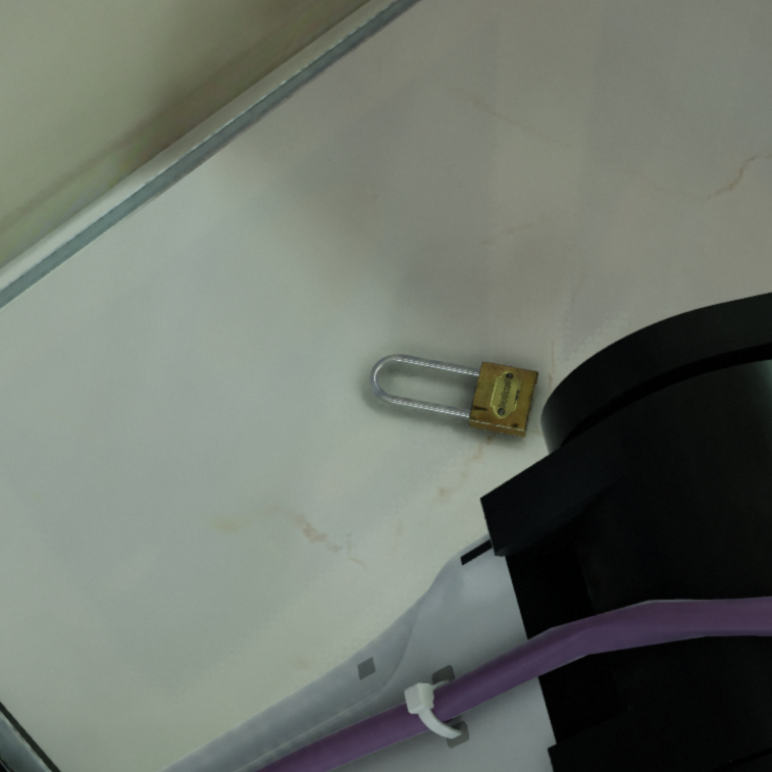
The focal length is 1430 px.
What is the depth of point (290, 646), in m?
0.598
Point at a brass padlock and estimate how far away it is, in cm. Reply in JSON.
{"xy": [510, 395], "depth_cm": 63.3}
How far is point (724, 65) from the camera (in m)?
0.730
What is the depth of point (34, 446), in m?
0.640
